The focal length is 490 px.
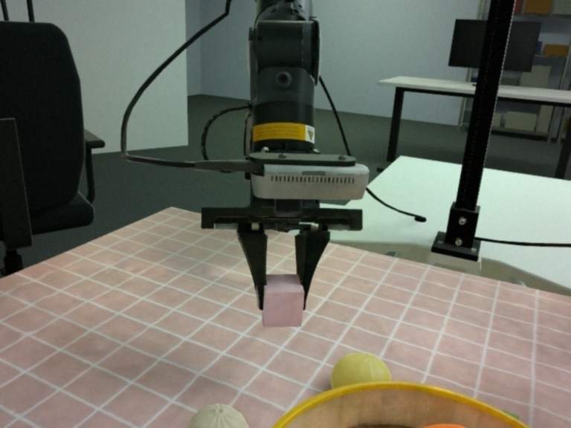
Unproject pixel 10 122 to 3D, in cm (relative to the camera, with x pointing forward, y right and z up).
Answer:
(132.1, -75.0, 24.8)

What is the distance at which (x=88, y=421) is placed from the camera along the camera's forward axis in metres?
0.402

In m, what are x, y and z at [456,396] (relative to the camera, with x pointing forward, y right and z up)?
(0.357, 0.126, -0.134)

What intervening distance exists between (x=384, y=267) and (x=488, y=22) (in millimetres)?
370

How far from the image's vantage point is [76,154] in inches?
59.97

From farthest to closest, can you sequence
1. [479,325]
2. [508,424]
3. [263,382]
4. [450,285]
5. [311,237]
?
[450,285] → [479,325] → [263,382] → [311,237] → [508,424]

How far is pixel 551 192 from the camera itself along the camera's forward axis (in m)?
1.125

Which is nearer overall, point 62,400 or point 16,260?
point 62,400

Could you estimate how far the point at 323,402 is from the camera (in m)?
0.354

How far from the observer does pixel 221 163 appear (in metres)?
0.351

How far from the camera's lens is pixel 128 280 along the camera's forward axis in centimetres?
62.5

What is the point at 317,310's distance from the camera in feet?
1.906

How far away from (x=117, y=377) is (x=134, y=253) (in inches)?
10.64

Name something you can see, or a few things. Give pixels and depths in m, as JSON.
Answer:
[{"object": "pink cube", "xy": [284, 307], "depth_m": 0.412}]

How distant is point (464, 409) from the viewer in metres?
0.359

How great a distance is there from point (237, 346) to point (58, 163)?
1.203 meters

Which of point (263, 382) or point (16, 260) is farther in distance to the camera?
point (16, 260)

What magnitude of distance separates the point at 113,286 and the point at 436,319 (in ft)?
1.305
